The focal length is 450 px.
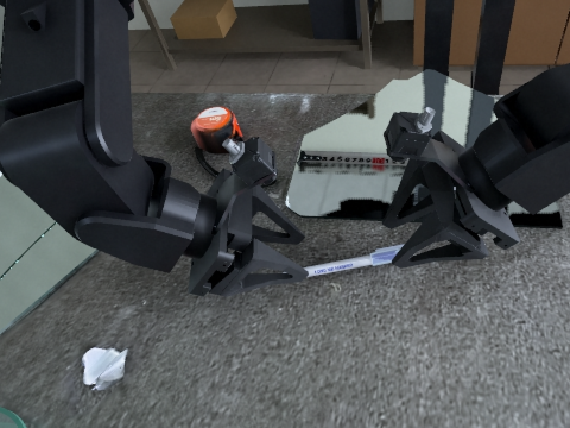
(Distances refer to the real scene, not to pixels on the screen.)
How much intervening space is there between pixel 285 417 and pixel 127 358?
0.174m

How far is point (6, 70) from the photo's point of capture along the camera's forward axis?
1.066 ft

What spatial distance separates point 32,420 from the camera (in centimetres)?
43.6

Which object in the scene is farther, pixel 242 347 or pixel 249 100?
pixel 249 100

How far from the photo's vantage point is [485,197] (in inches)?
13.55

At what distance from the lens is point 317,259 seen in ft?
1.585

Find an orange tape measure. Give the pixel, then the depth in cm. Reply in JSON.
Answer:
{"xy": [220, 119], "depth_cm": 60.4}

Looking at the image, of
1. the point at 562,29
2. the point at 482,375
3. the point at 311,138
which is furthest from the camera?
the point at 562,29

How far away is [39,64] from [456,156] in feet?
1.042

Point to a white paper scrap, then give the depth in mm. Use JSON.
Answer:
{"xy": [106, 366], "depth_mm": 453}

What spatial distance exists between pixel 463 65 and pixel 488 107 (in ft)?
4.854

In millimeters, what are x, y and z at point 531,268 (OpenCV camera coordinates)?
(242, 53, 424)

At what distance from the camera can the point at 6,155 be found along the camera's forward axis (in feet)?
1.002

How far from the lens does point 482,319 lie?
0.403m

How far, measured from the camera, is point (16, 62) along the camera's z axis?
325mm

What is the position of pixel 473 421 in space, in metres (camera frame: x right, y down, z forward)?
(0.152, 0.167, 0.352)

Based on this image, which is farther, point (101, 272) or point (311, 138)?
point (311, 138)

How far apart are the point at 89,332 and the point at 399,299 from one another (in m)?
0.324

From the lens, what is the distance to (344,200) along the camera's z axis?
0.524 metres
